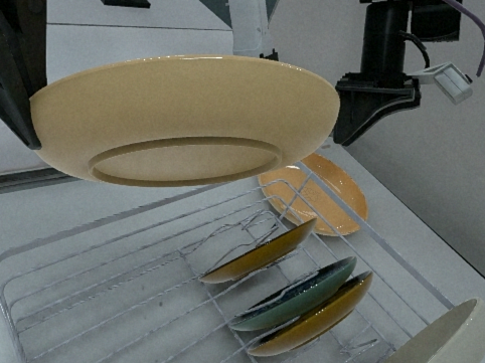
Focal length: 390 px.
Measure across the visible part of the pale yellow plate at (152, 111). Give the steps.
Actual size ≈ 15.8 cm
Edge pixels: (36, 132), (338, 108)
Size in pixels = √((338 − 36)² + (132 − 108)²) = 303 px
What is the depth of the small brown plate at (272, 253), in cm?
41.4
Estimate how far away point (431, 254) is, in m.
0.655
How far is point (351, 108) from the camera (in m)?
0.546
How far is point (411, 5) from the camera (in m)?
0.550
